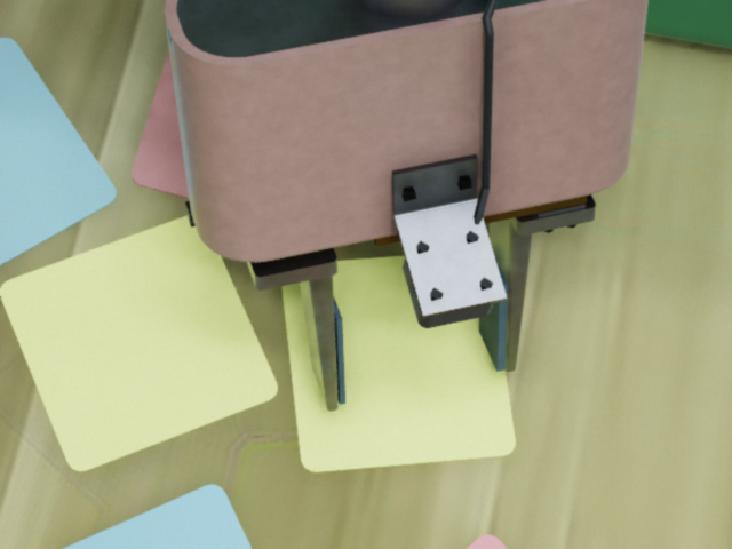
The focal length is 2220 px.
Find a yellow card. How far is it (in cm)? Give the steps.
Location: (172, 353)
Edge pixels: (34, 380), (241, 301)
Span in pixels = √((241 - 34)² + (380 - 301)²) = 222 px
Physical span ≈ 7.8 cm
Depth = focal length · physical span / span in pixels = 2220 · 7.8 / 222 = 78.0 cm
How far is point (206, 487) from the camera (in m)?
0.762
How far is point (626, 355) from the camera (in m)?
0.798
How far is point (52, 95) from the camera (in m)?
0.814
